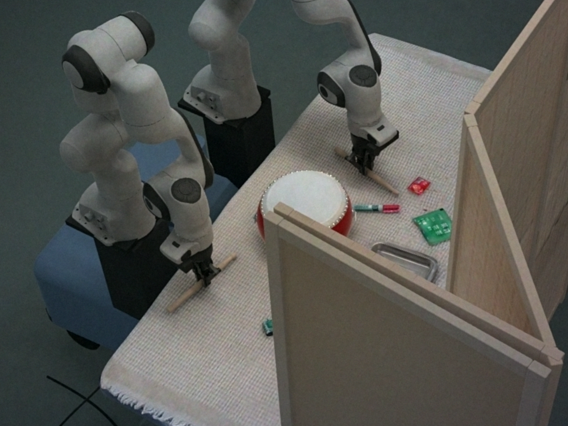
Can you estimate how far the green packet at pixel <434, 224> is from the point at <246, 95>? 0.65 m.
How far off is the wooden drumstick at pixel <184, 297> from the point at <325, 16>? 0.76 m.
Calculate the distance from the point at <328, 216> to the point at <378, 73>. 0.40 m.
